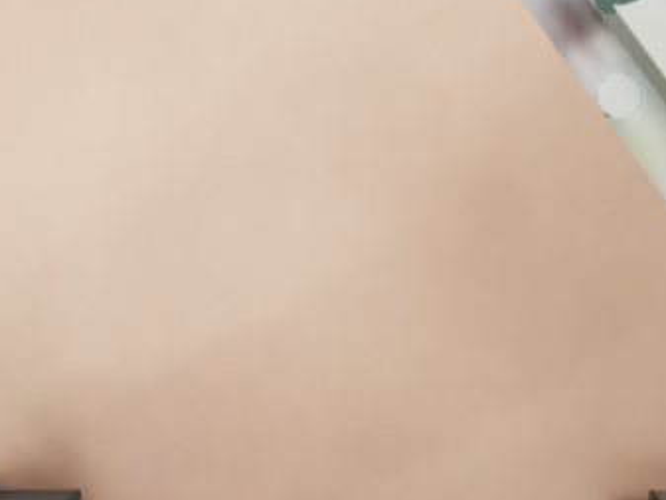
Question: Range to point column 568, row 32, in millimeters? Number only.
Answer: 64

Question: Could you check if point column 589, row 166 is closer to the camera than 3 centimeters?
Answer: nope

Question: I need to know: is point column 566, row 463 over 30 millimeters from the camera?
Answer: yep

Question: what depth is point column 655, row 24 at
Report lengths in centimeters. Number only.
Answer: 6.0

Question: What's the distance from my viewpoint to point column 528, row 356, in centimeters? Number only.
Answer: 6.3

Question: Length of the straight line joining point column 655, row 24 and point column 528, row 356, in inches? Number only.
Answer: 1.7

